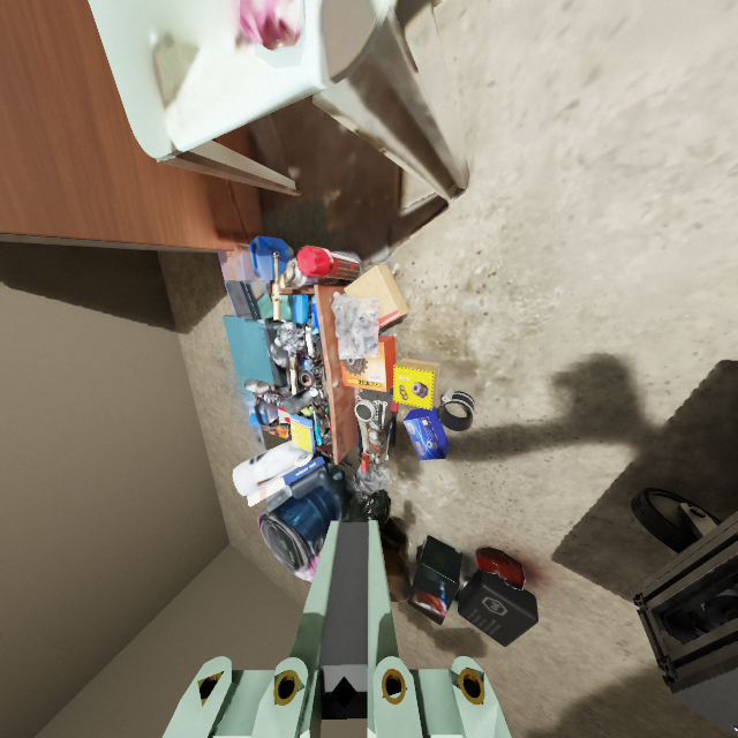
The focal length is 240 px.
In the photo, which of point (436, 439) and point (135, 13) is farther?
point (436, 439)

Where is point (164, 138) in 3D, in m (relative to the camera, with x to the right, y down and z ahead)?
(-0.307, -0.345, 0.354)

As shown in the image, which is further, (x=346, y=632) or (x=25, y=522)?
(x=25, y=522)

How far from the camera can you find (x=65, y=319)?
3.372ft

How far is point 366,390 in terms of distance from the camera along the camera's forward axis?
2.805 ft

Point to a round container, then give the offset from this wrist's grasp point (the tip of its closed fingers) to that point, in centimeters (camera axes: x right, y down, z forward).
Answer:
(277, 533), offset (-35.6, 56.5, 82.0)

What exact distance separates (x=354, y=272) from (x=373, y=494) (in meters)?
0.852

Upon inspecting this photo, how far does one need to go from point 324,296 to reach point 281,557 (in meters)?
1.046

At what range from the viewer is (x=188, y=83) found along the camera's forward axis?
303 mm

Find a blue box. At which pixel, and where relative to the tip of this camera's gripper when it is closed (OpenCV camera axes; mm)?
[429, 435], offset (195, 120, 619)

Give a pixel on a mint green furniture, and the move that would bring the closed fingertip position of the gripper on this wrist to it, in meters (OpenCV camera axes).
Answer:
(393, 84), offset (0.037, -0.430, 0.171)

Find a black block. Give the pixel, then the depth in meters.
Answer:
(497, 610), 0.835 meters

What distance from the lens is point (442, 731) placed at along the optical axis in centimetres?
5.5

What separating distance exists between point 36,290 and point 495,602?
2103mm

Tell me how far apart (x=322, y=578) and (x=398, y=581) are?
44.45 inches

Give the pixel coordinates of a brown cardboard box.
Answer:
(381, 288)

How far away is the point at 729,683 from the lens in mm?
303

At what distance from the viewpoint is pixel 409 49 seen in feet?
0.757

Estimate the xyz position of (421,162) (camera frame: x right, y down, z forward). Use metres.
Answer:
(0.091, -0.360, 0.410)

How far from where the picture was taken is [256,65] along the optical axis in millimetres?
255

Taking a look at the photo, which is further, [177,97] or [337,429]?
[337,429]

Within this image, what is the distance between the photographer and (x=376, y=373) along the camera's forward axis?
28.93 inches
